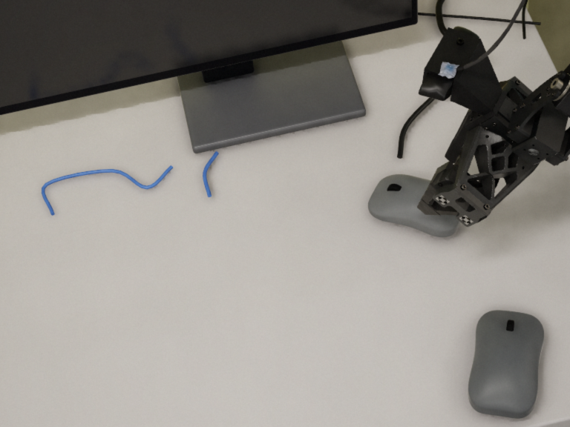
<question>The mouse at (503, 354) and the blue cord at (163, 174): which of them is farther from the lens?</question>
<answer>The blue cord lies farther out.</answer>
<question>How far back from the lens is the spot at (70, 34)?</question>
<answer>Somewhere near 1.30 m.</answer>
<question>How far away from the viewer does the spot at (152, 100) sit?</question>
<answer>Roughly 1.45 m from the viewpoint.</answer>
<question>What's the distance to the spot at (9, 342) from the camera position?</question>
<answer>Approximately 1.26 m.</answer>
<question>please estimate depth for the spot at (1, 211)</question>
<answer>It's about 1.37 m away.</answer>
